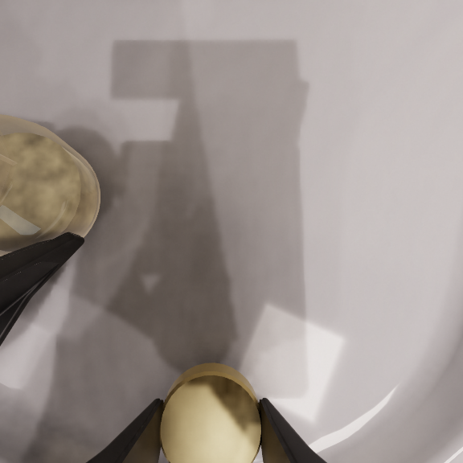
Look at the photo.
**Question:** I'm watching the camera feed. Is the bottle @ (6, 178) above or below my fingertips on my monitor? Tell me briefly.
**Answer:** The bottle @ (6, 178) appears above the fingertips in the camera image.

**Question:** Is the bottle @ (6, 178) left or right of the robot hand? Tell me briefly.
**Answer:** Left for the bottle @ (6, 178).

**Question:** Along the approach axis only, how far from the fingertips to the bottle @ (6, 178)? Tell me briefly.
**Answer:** 1.1 cm from the fingertips.

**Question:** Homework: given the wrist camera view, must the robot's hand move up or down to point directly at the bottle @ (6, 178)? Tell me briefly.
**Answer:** Direction: up.

